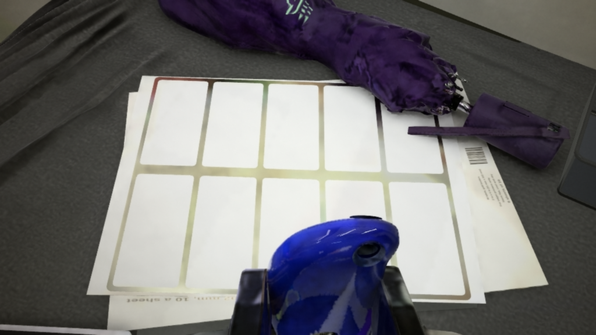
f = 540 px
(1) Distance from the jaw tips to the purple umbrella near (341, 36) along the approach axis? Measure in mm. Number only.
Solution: 365
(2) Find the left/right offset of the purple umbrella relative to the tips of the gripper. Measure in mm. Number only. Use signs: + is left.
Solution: -32
